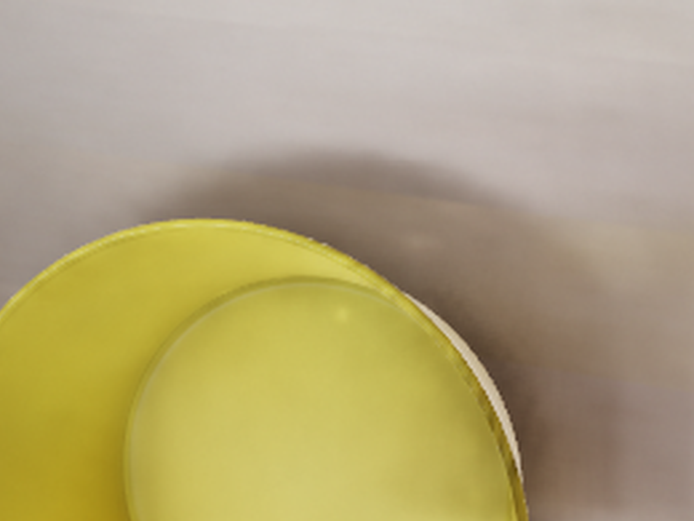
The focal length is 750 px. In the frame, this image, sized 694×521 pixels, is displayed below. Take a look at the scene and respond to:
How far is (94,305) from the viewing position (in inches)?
6.53

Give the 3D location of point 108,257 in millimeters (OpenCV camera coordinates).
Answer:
(-41, 0, 152)

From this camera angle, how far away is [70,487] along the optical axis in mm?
184

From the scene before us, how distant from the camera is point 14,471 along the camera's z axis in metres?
0.17

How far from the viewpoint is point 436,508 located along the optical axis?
6.59 inches

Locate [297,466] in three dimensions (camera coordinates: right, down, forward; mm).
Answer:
(-11, 48, 180)

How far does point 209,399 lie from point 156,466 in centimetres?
2.2

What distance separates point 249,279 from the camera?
0.18 meters

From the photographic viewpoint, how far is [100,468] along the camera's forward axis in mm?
191

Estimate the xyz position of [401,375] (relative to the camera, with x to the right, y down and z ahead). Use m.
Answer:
(0.013, 0.026, 0.171)

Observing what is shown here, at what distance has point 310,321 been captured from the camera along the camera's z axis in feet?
0.59

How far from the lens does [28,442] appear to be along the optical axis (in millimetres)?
174

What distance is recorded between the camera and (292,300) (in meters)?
0.18
